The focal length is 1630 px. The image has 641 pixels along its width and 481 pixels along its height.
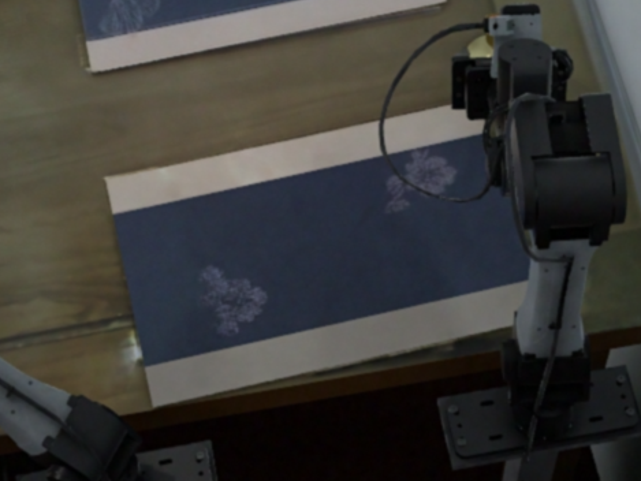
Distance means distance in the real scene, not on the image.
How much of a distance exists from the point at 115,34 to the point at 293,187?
315 millimetres

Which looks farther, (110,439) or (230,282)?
(230,282)

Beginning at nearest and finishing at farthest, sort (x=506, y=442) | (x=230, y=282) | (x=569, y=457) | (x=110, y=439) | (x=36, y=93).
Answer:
(x=110, y=439)
(x=506, y=442)
(x=230, y=282)
(x=36, y=93)
(x=569, y=457)

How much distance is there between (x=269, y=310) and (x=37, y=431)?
0.34 m

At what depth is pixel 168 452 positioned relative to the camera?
5.697 feet

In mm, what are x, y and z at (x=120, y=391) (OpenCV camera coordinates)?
(-219, 166, 1795)

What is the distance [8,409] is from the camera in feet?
5.18

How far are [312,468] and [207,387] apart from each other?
79.2 cm

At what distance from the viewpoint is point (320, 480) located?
8.323ft

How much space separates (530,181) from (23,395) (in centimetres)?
53.5

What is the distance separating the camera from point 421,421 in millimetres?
2578

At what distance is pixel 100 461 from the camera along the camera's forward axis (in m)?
1.61

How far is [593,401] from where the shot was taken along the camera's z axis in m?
1.75

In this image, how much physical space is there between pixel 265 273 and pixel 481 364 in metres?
0.26

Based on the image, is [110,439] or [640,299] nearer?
[110,439]

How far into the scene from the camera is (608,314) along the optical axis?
71.62 inches

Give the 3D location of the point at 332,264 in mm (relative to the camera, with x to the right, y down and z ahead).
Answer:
(14, 27, 1856)

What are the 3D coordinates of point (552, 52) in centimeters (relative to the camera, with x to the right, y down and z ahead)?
(24.4, -19.7, 171.2)

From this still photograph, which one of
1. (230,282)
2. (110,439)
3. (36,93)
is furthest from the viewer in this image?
(36,93)

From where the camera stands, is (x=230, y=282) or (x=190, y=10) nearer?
(x=230, y=282)

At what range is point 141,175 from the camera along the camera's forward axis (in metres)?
1.92

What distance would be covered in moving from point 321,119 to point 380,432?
0.77 metres

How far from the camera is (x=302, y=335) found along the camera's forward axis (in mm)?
1814
